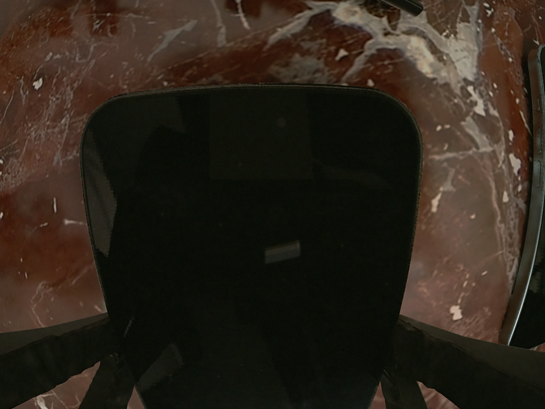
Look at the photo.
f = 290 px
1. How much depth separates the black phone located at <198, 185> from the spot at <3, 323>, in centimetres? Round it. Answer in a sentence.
Relative to the camera, the spot at <3, 323> is deeper than the black phone located at <198, 185> by 5 cm.
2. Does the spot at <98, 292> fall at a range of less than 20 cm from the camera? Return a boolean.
True
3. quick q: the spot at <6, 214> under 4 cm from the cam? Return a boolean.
False
